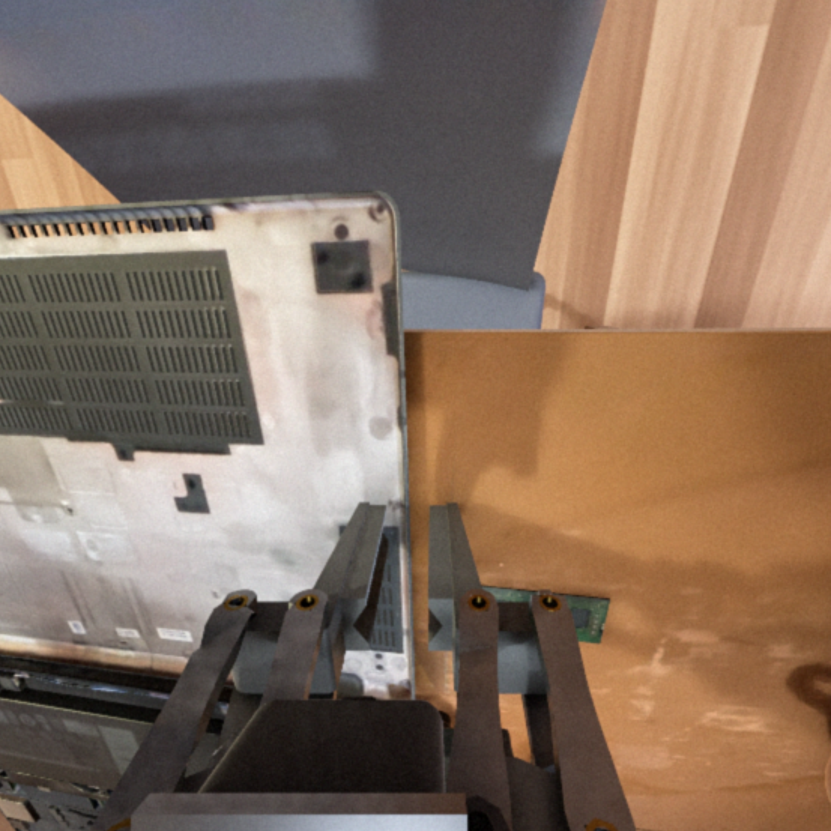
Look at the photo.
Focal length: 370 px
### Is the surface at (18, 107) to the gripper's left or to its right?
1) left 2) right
1

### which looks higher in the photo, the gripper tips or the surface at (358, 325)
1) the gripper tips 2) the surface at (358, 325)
2

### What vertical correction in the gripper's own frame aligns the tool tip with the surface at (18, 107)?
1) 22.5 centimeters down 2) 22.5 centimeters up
2

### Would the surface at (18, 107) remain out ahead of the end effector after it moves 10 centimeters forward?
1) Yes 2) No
1

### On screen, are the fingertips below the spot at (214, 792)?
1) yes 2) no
2

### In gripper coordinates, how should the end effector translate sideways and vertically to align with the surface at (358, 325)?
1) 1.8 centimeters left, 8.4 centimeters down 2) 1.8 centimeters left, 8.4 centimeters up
2

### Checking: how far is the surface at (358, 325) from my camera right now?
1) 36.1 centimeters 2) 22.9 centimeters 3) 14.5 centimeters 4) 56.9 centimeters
3

